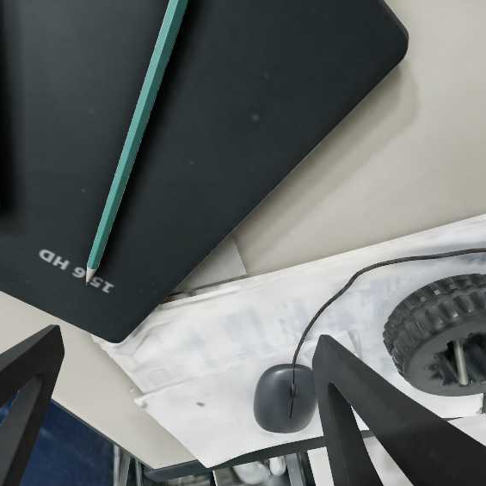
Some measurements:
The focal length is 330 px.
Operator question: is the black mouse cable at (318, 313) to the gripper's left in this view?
No
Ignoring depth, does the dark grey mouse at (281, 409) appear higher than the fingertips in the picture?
No
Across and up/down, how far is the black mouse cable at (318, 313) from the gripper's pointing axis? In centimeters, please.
8.9cm to the right, then 8.3cm down
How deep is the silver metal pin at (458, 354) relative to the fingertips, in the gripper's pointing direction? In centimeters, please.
Approx. 9.0cm
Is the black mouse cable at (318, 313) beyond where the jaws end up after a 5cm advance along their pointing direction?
Yes
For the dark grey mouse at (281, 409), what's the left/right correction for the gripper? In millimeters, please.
68mm to the right
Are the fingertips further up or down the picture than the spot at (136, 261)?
Down
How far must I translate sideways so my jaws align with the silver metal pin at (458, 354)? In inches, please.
7.3in to the right
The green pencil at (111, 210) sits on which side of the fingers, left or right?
Left
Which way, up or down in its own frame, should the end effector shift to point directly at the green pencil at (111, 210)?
Up
